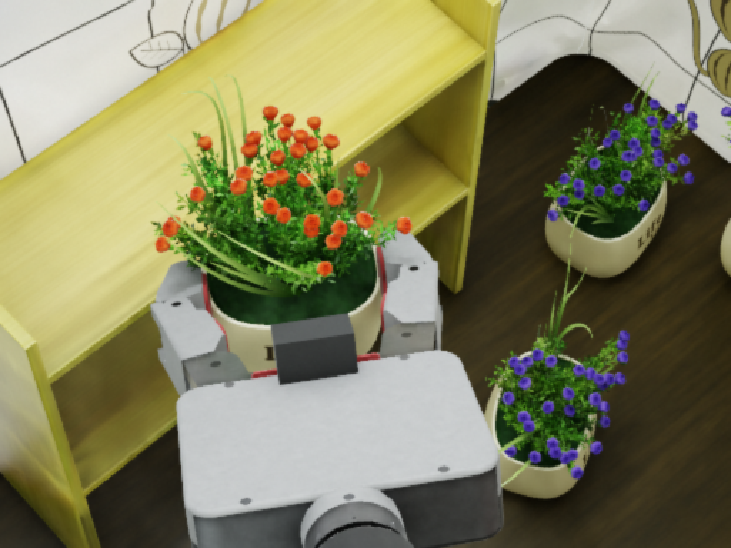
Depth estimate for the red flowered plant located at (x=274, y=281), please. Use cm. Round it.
About 93 cm
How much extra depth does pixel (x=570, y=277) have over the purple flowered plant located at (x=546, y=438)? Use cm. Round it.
About 22 cm
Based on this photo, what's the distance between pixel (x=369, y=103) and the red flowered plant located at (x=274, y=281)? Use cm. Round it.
About 24 cm
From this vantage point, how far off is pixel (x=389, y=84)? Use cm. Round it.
About 114 cm
